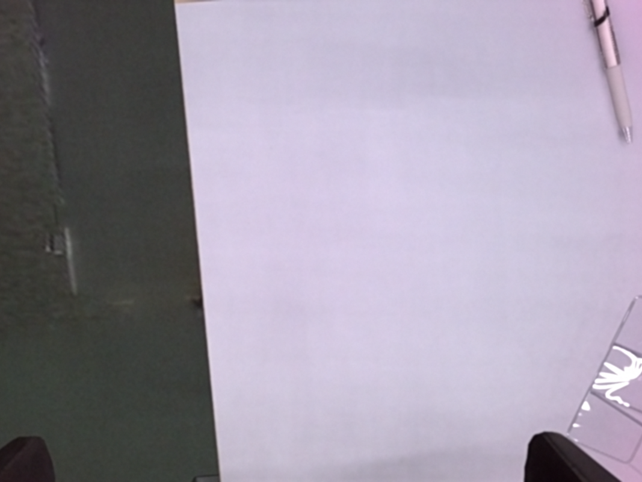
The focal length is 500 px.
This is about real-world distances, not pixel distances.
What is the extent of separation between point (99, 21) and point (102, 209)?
1.218 feet

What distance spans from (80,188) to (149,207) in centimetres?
14.5

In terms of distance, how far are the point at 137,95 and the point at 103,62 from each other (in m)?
0.092

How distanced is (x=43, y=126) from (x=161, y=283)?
0.394 m

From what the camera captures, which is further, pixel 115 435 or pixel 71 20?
pixel 115 435

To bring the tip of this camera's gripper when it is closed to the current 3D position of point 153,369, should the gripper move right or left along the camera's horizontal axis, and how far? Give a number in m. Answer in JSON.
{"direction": "left", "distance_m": 0.348}

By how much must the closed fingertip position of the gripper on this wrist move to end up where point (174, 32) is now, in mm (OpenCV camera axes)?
(-287, -456, 875)

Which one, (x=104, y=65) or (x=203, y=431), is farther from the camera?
(x=203, y=431)

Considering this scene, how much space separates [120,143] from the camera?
983 mm

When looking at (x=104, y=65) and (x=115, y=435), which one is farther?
(x=115, y=435)

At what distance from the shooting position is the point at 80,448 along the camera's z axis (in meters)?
1.032

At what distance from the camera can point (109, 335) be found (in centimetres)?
101.5

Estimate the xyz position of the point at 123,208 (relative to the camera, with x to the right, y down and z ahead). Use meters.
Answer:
(-0.407, -0.066, 0.994)

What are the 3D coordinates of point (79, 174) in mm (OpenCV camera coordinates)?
(-492, -135, 983)

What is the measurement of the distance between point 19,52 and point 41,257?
0.411 meters

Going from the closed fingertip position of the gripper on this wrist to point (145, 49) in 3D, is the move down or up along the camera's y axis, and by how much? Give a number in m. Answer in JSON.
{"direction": "up", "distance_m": 0.422}

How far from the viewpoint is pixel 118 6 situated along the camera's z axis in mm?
961

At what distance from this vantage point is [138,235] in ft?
3.284

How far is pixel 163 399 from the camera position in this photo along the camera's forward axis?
40.67 inches

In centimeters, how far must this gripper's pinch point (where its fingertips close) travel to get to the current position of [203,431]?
104.4

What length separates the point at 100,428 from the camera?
103.0cm

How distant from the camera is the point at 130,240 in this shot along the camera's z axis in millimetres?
1001

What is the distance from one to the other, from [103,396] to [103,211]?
391 mm

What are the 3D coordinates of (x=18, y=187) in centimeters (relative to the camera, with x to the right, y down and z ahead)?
(-61.6, -10.9, 97.8)

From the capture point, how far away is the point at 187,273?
1.014m
